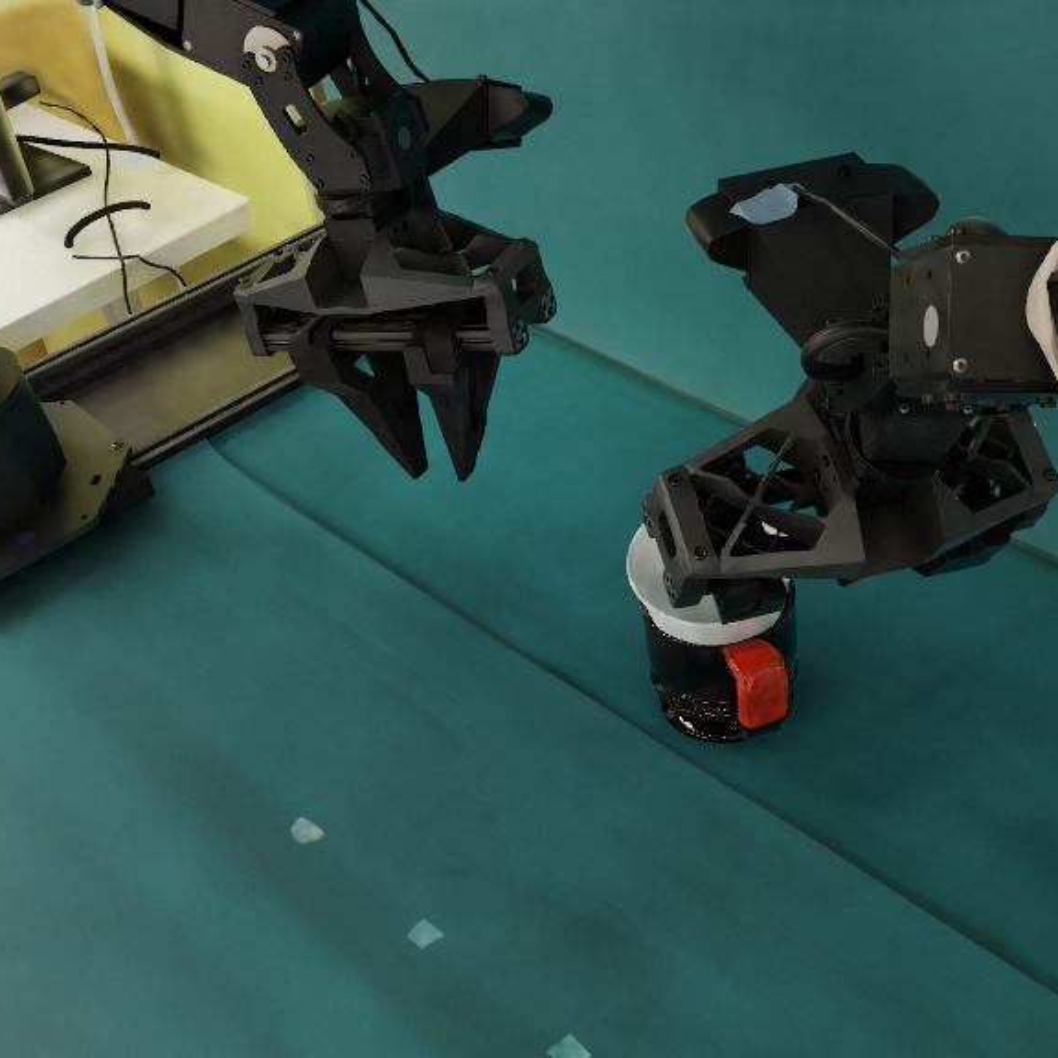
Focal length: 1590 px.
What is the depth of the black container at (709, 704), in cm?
76.8
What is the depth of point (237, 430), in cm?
107.8
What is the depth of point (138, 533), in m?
1.001
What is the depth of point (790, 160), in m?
0.877
